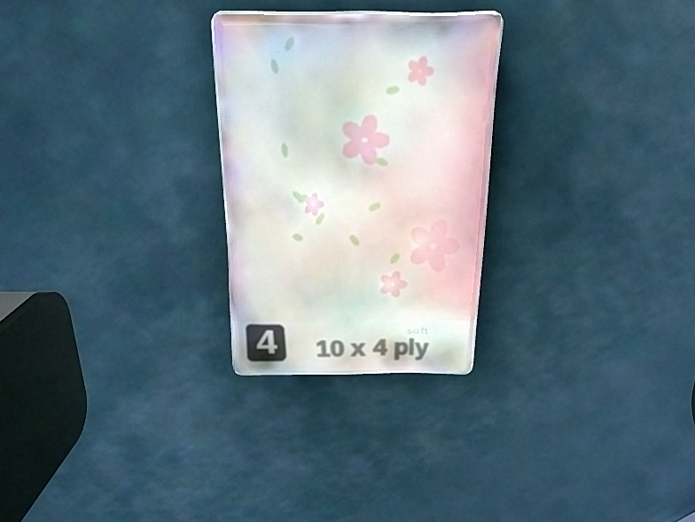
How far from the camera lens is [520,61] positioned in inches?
5.43

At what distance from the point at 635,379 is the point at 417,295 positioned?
74mm

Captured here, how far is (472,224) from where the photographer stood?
0.125 metres

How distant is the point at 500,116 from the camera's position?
14.2 cm

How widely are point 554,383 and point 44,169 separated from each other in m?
0.134

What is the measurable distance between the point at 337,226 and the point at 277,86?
28mm

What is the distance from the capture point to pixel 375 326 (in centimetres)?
13.2

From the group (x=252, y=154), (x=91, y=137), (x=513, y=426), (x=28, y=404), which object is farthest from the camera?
(x=513, y=426)

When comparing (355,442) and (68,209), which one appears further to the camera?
(355,442)

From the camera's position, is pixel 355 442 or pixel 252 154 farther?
pixel 355 442

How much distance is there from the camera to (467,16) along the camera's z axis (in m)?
0.113

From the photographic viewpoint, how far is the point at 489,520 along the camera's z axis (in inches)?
7.09

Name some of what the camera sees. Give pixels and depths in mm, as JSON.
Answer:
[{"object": "small rectangular pack", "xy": [379, 127], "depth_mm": 119}]

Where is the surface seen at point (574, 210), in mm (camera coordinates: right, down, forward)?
(54, -12, 149)

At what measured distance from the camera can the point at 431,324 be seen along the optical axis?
0.132m

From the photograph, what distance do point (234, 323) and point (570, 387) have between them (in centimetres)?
9.0

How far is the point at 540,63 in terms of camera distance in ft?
0.452

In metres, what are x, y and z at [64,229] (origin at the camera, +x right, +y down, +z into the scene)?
(-0.066, -0.007, 0.153)
